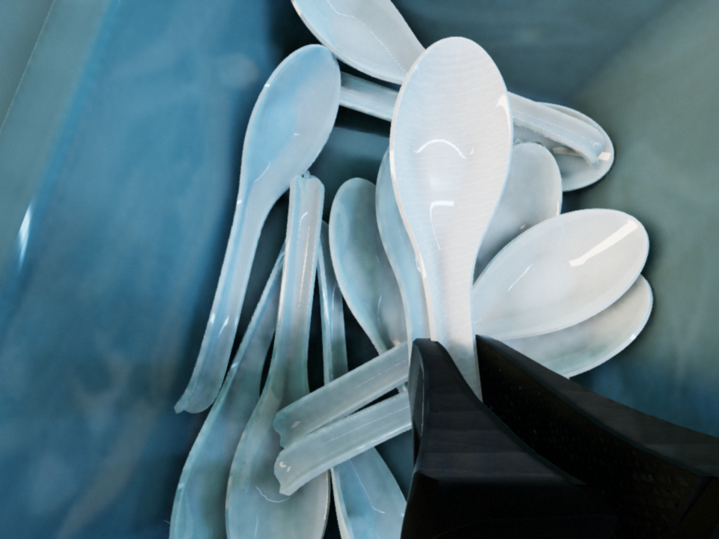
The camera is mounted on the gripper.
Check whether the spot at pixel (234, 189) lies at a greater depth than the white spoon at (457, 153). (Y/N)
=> Y
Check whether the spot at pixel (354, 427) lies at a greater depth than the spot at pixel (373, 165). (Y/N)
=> N
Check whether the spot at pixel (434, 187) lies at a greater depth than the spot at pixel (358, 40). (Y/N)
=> N
